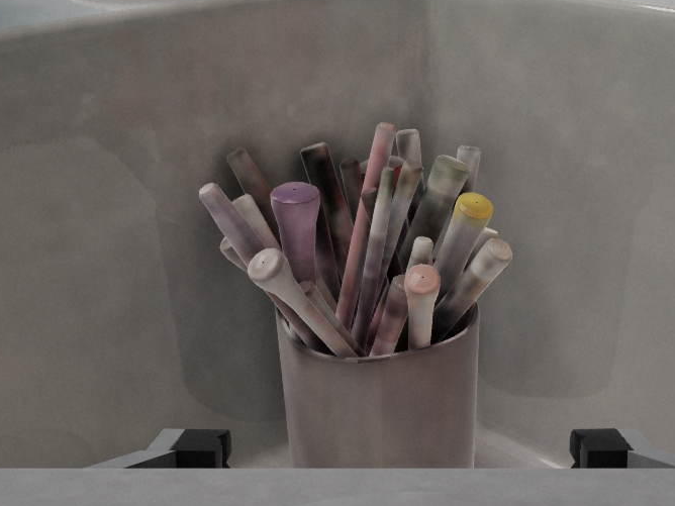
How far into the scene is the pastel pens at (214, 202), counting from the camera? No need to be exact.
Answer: Its depth is about 24 centimetres.
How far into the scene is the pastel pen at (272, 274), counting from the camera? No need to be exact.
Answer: Its depth is about 23 centimetres.
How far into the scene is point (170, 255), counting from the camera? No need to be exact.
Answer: Its depth is about 31 centimetres.
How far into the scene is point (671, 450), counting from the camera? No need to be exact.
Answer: Its depth is about 31 centimetres.
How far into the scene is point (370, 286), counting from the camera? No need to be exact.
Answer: Its depth is about 28 centimetres.
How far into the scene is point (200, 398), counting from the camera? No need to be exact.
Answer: Its depth is about 34 centimetres.
